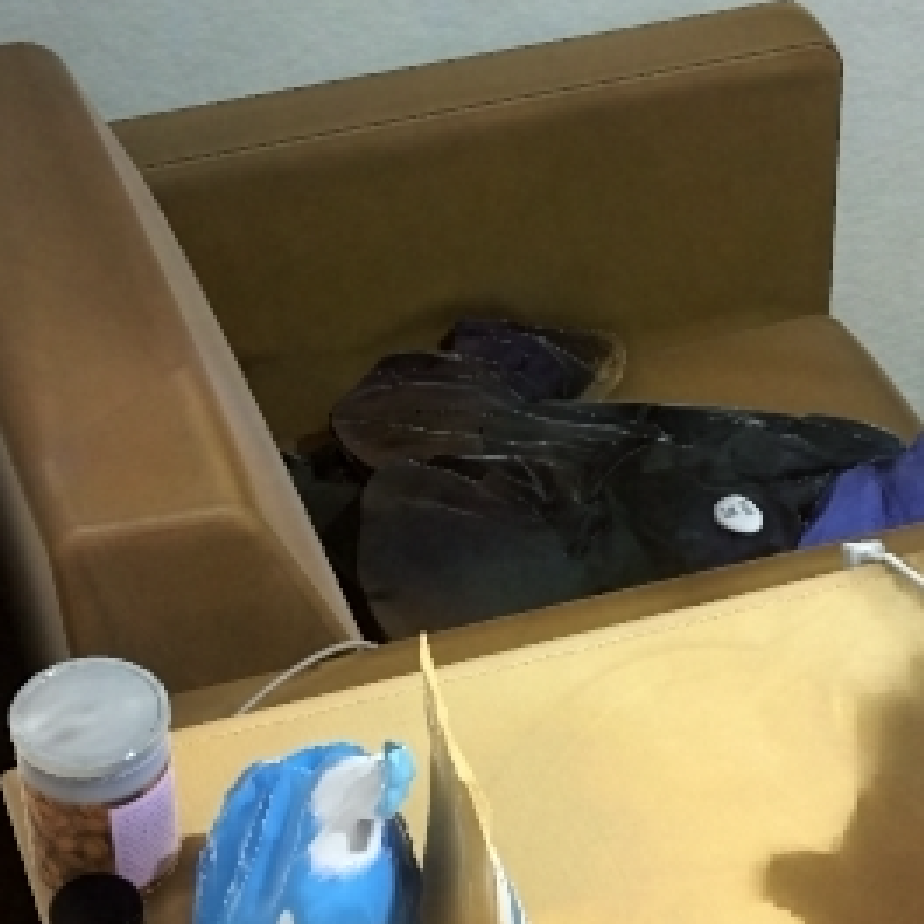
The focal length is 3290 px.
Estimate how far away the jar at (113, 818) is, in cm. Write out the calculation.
Physical size ≈ 8.2 cm
Edge pixels: (28, 829), (178, 811)
Size in pixels = √((178 − 28)² + (829 − 811)²) = 151 px
Depth = focal length × physical size ÷ size in pixels = 3290 × 8.2 ÷ 151 = 178.7 cm
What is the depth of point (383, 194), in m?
2.609
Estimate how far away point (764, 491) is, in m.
2.370
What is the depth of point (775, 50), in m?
2.642
